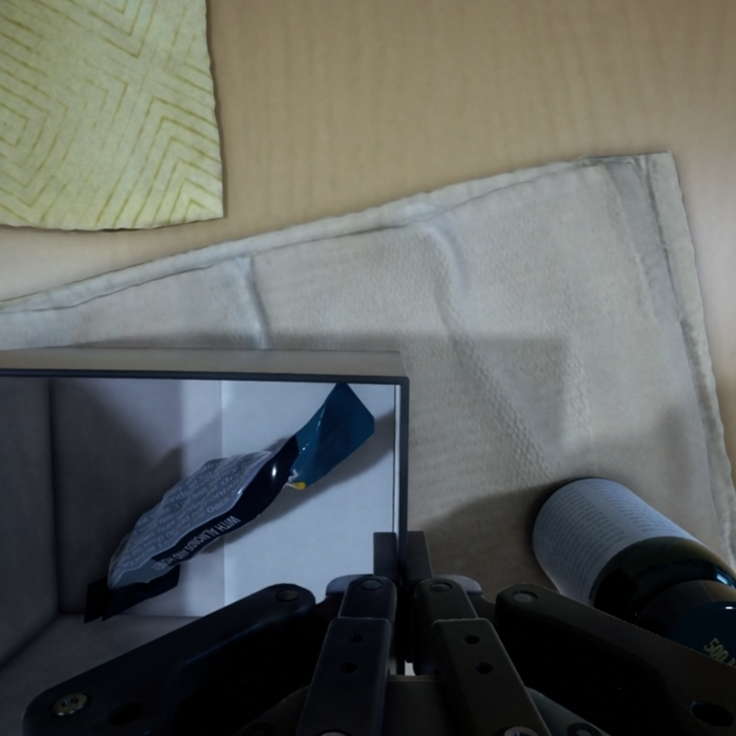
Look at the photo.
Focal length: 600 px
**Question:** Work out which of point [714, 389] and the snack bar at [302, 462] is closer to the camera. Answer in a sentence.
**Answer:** That would be the snack bar at [302, 462].

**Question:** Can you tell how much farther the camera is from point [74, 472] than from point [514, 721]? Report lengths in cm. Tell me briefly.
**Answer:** Close to 17.2cm.

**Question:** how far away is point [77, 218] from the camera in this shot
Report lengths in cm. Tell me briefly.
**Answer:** Close to 24.9cm.

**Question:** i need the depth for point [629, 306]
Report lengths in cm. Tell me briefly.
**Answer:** 25.2cm from the camera.

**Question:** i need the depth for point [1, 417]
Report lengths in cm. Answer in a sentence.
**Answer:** I'd say 22.3cm.

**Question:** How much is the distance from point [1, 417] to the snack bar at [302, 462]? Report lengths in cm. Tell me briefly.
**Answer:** Roughly 12.3cm.

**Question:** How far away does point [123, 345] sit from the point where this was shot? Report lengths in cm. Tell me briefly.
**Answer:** About 25.5cm from the camera.

